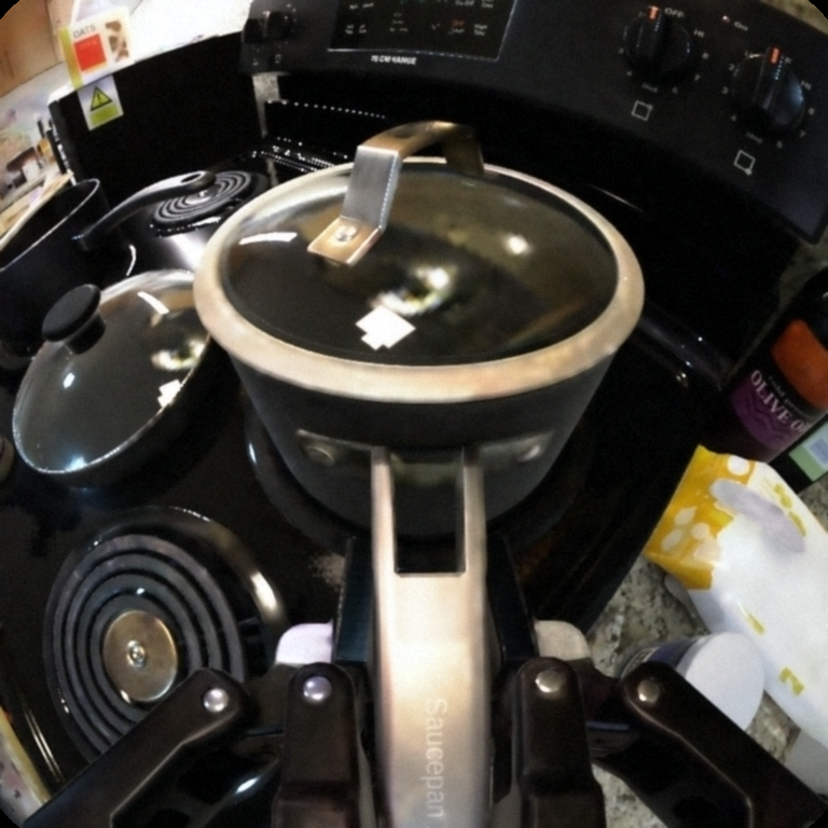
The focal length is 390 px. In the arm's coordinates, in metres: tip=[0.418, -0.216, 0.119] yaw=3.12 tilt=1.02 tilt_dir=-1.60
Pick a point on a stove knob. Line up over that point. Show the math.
Stove knob: at (742, 110)
Spot straight below the gripper: (419, 602)
Gap right in the picture ≈ 0.185 m
Gap up in the picture ≈ 0.188 m
Picture right, in the arm's axes = (cos(yaw), sin(yaw)) = (cos(3.12), sin(3.12)) = (-1.000, 0.022)
Picture up, in the arm's axes = (-sin(yaw), cos(yaw)) = (-0.022, -1.000)
Move = gap right · picture right + gap up · picture up = 0.185 · (-1.000, 0.022) + 0.188 · (-0.022, -1.000) = (-0.189, -0.184) m
Target = tip + move = (0.418, -0.216) + (-0.189, -0.184) = (0.229, -0.400) m
Length of the move = √((-0.189)² + (-0.184)²) = 0.264 m
Lined up before moving (within 0.02 m)? 0.264 ≥ 0.02, so no
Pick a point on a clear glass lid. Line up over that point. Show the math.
Clear glass lid: at (164, 362)
Spot straight below the gripper: (419, 602)
Gap right in the picture ≈ -0.165 m
Gap up in the picture ≈ 0.127 m
Picture right, in the arm's axes = (cos(yaw), sin(yaw)) = (cos(3.12), sin(3.12)) = (-1.000, 0.022)
Picture up, in the arm's axes = (-sin(yaw), cos(yaw)) = (-0.022, -1.000)
Move = gap right · picture right + gap up · picture up = -0.165 · (-1.000, 0.022) + 0.127 · (-0.022, -1.000) = (0.162, -0.131) m
Target = tip + move = (0.418, -0.216) + (0.162, -0.131) = (0.580, -0.347) m
Length of the move = √(0.162² + (-0.131)²) = 0.208 m
Lined up before moving (within 0.02 m)? 0.208 ≥ 0.02, so no
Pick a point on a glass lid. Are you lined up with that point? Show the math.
Glass lid: at (346, 295)
Spot straight below the gripper: (419, 602)
Gap right in the picture ≈ -0.022 m
Gap up in the picture ≈ 0.062 m
Picture right, in the arm's axes = (cos(yaw), sin(yaw)) = (cos(3.12), sin(3.12)) = (-1.000, 0.022)
Picture up, in the arm's axes = (-sin(yaw), cos(yaw)) = (-0.022, -1.000)
Move = gap right · picture right + gap up · picture up = -0.022 · (-1.000, 0.022) + 0.062 · (-0.022, -1.000) = (0.021, -0.062) m
Target = tip + move = (0.418, -0.216) + (0.021, -0.062) = (0.439, -0.278) m
Length of the move = √(0.021² + (-0.062)²) = 0.065 m
Lined up (within 0.02 m)? 0.065 ≥ 0.02, so no
